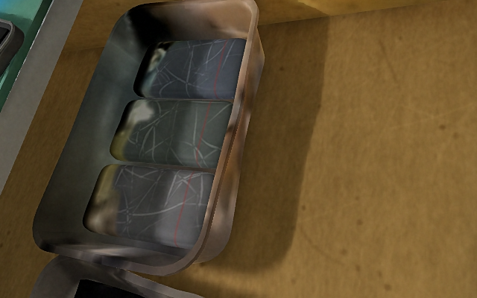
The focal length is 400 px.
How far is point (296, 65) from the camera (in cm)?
24.5
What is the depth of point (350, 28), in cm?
24.1
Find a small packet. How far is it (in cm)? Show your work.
Pixel: (160, 138)
Edges: (168, 165), (173, 99)
Size in pixels = sqrt((173 - 168)^2 + (165 - 99)^2) = 66 px
Physical size: about 4.2 cm
Distance from the camera = focal length * physical size / size in pixels = 400 * 4.2 / 66 = 25.5 cm
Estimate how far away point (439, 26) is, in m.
0.219
